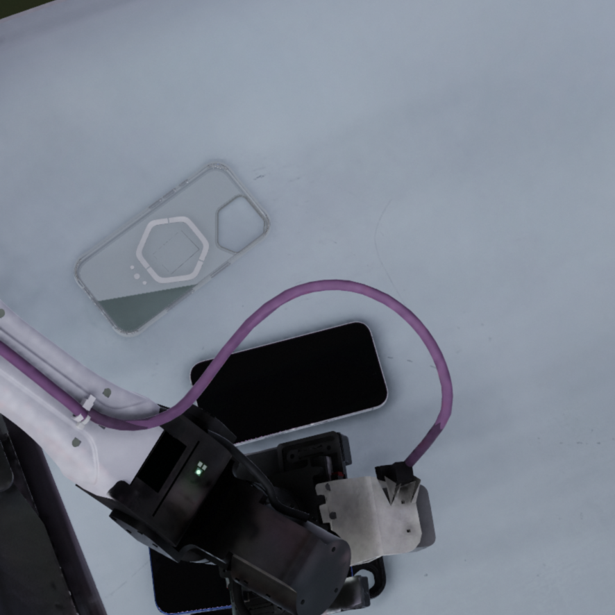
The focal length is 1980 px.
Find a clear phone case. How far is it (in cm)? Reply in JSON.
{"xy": [183, 239], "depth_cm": 157.3}
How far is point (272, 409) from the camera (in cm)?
154.2
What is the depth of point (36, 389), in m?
1.143
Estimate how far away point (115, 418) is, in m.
1.166
